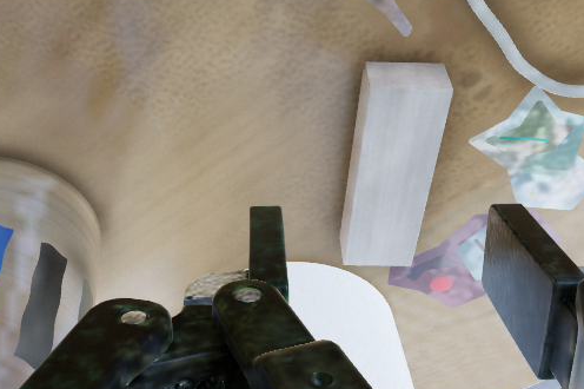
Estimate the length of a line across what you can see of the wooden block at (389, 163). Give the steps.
Real span ~ 2.7 cm
Edges: (350, 158), (434, 170)
Apparent span = sqrt((434 - 350)**2 + (170 - 158)**2) = 85 px
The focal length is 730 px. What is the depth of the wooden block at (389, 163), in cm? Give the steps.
Depth = focal length * real span / apparent span = 730 * 2.7 / 85 = 23.2 cm
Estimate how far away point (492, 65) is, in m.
0.225
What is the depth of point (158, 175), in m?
0.252
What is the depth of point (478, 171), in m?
0.253
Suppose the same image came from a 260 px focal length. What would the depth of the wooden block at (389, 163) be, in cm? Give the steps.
Depth = focal length * real span / apparent span = 260 * 2.7 / 85 = 8.3 cm
